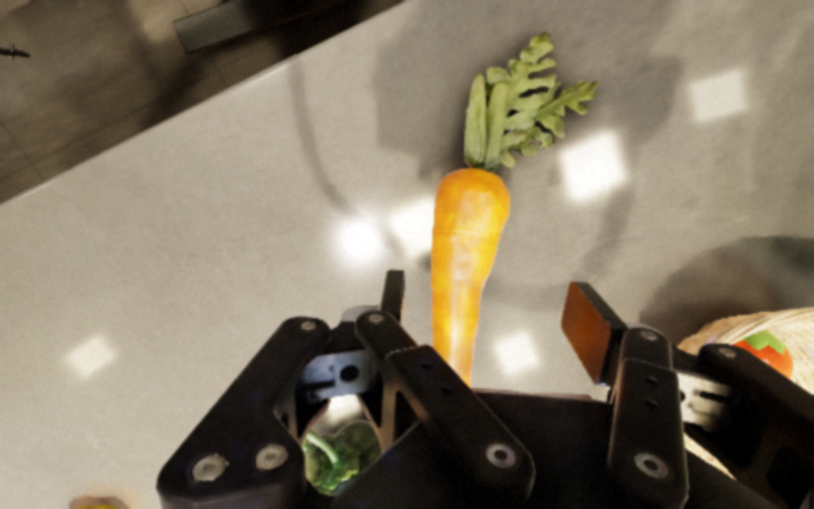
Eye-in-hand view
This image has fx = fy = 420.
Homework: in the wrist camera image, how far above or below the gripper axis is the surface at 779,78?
Up 8.3 centimetres
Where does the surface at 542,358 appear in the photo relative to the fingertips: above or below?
Below
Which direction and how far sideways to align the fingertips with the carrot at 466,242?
Left 0.2 centimetres
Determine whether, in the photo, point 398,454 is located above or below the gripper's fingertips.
Below
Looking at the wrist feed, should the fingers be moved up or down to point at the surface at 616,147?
Up
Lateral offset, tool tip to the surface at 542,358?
Right 6.0 centimetres
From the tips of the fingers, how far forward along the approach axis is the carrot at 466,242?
4.3 centimetres
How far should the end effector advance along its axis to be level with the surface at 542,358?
9.1 centimetres
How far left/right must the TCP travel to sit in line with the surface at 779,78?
Right 16.5 centimetres
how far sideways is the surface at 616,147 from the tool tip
Right 8.5 centimetres
